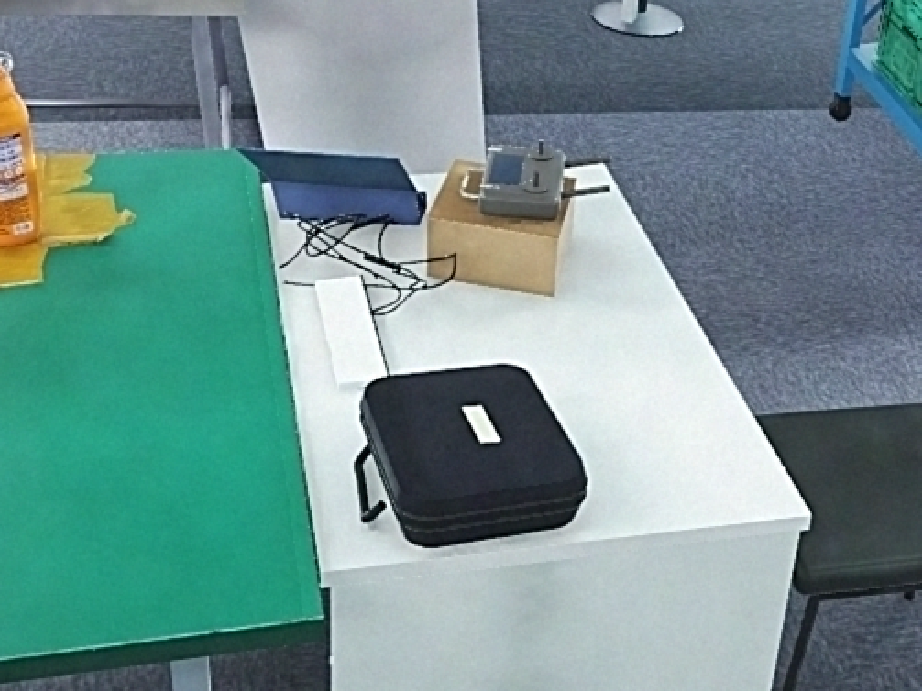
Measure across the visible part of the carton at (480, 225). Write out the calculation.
True span ≈ 23.2 cm
Edges: (429, 211), (568, 250)
Span in the image = sqrt((568 - 429)^2 + (250 - 211)^2) = 144 px
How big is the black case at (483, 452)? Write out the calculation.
True span ≈ 29.0 cm
Edges: (354, 467), (573, 443)
Span in the image = sqrt((573 - 354)^2 + (467 - 443)^2) = 220 px
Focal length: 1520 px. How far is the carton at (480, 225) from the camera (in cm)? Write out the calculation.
Depth = focal length * true span / span in the image = 1520 * 23.2 / 144 = 244.9 cm
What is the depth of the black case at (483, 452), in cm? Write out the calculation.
Depth = focal length * true span / span in the image = 1520 * 29.0 / 220 = 200.4 cm
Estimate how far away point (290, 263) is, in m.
2.375
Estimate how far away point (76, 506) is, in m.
1.816
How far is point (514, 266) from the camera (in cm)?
234.4
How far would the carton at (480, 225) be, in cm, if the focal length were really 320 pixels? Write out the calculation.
Depth = focal length * true span / span in the image = 320 * 23.2 / 144 = 51.6 cm
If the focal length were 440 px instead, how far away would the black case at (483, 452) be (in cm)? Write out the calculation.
Depth = focal length * true span / span in the image = 440 * 29.0 / 220 = 58.0 cm
